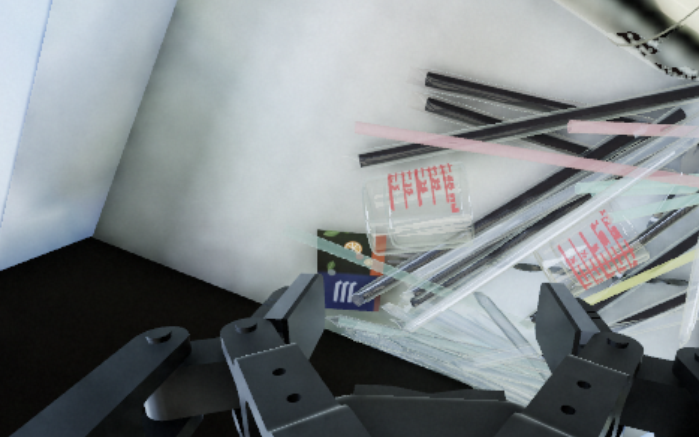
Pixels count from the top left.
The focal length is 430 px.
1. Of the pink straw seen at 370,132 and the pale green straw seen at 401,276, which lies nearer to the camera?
the pink straw
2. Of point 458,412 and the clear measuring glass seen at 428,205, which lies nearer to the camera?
point 458,412
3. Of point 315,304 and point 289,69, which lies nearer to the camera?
point 315,304
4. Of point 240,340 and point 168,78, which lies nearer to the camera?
point 240,340
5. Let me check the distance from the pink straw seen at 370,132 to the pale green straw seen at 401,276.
8.5 cm
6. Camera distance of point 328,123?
22.4 cm
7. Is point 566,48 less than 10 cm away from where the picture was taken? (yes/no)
no
